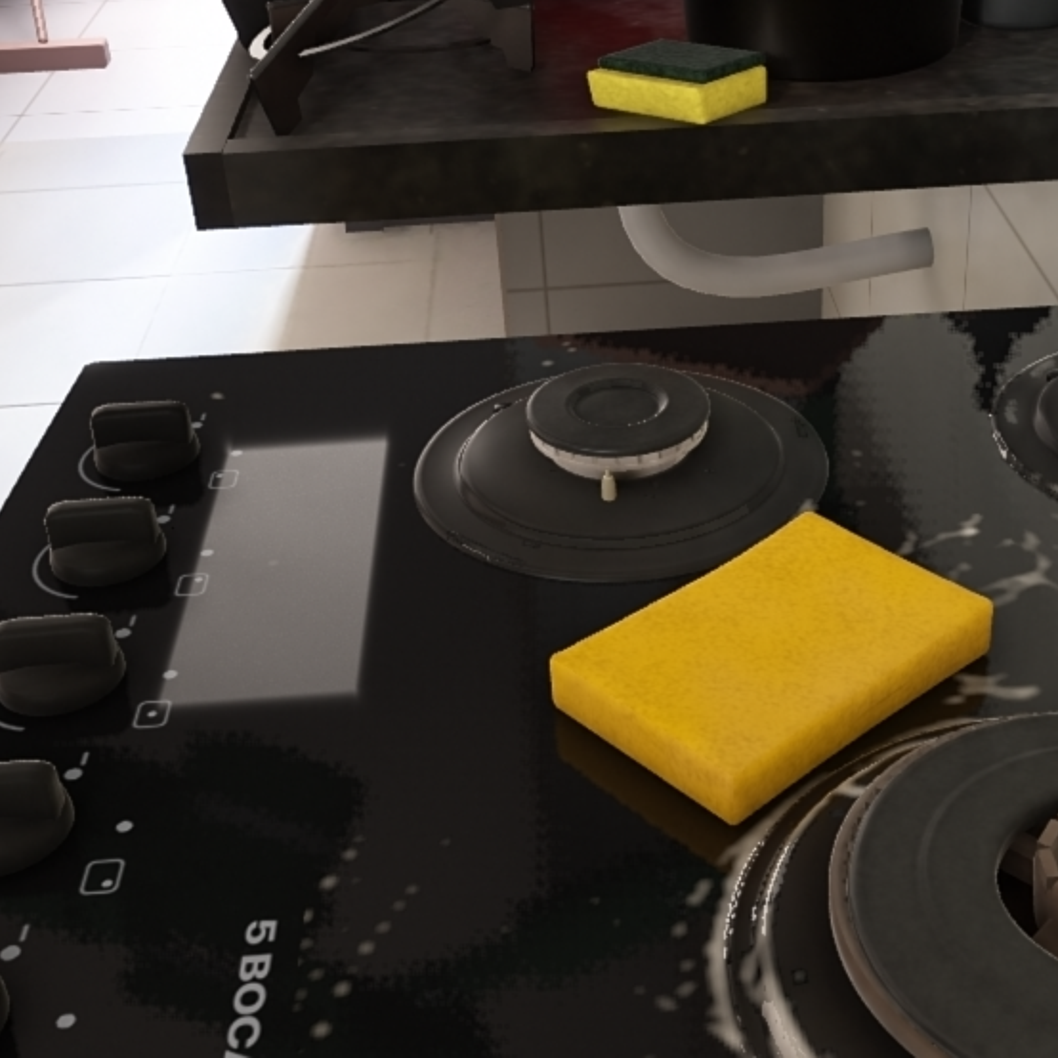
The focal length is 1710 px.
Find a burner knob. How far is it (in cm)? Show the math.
Location: (121, 438)
Opposite edges: (95, 446), (196, 433)
Size in the image = sqrt((196 - 95)**2 + (446 - 433)**2) = 102 px
True size ~ 3.8 cm
Distance from the camera = focal length * true size / size in the image = 1710 * 3.8 / 102 = 63.7 cm
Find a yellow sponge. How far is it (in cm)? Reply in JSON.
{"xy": [797, 659], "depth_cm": 52.2}
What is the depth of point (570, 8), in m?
1.154
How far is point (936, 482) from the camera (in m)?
0.645
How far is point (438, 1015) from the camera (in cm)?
43.2
